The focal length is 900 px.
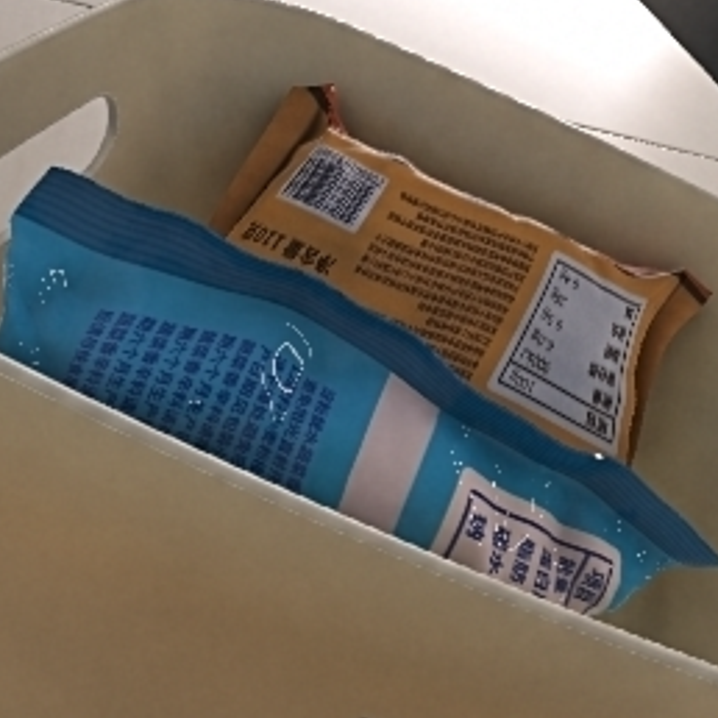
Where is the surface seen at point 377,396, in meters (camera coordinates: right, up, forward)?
(0.005, -0.006, 0.175)

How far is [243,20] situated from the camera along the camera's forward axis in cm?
27.6

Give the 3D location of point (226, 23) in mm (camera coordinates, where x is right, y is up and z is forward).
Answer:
(-39, 104, 274)

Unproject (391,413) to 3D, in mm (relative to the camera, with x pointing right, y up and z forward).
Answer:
(7, -9, 174)

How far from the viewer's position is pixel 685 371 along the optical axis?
31.1cm

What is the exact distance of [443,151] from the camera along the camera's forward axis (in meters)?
0.295

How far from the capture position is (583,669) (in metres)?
0.150

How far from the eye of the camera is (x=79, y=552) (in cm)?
17.4

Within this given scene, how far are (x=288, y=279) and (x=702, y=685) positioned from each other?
0.330 feet

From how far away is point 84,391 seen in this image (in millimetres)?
157

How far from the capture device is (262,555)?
155 millimetres

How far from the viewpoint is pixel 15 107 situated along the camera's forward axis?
8.56 inches

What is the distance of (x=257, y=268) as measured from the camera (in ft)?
0.562
